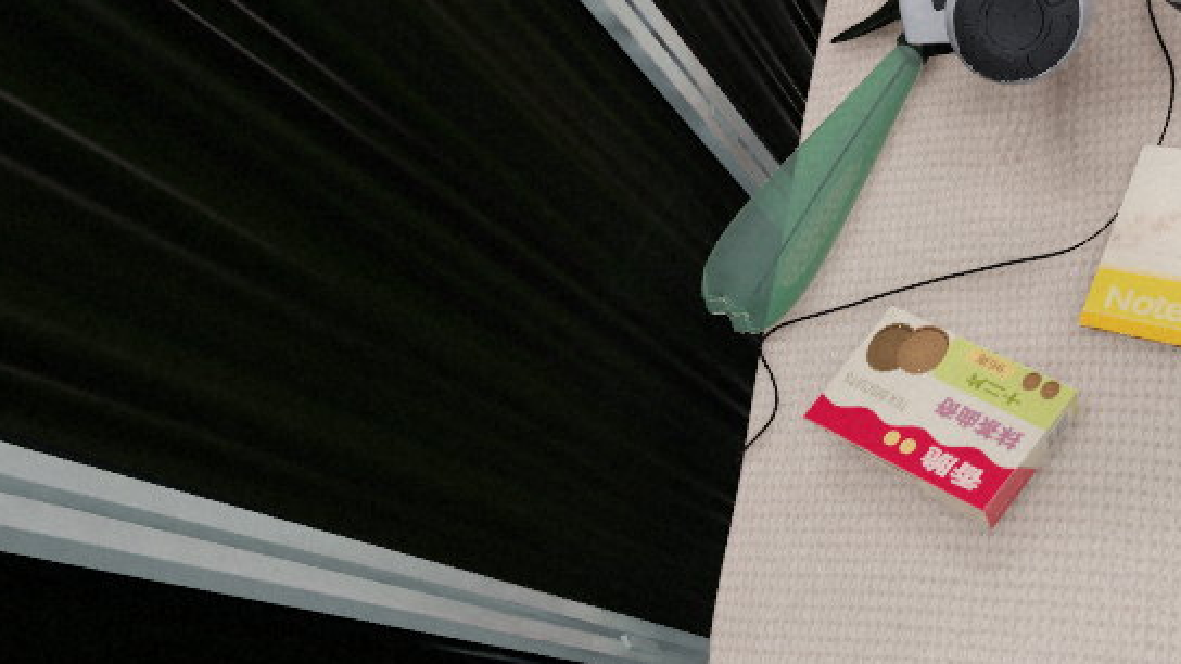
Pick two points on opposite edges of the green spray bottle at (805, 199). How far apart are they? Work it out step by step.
Actual span ≈ 28.5 cm
Opposite edges: (728, 316), (909, 45)
Apparent span = √((909 − 728)² + (316 − 45)²) = 326 px
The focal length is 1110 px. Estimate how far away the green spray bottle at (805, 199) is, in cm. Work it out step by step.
Distance = focal length × actual span ÷ apparent span = 1110 × 28.5 ÷ 326 = 97.0 cm
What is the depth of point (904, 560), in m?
0.867
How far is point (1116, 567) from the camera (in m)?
0.797
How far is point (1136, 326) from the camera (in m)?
0.827
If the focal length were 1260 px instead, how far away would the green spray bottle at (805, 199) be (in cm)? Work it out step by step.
Distance = focal length × actual span ÷ apparent span = 1260 × 28.5 ÷ 326 = 110.2 cm
